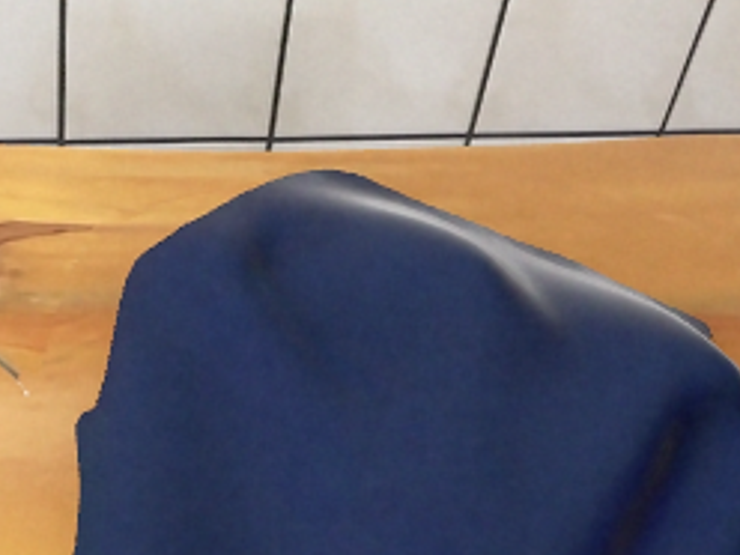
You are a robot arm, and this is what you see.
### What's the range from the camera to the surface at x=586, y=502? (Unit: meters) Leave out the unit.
0.306

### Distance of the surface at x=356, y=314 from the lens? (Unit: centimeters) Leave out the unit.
36.2

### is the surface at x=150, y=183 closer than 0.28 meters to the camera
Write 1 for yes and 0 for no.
0

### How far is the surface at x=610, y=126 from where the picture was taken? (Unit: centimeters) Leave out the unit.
108.8

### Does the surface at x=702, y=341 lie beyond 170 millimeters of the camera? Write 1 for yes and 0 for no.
1

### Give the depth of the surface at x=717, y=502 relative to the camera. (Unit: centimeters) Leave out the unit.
33.1

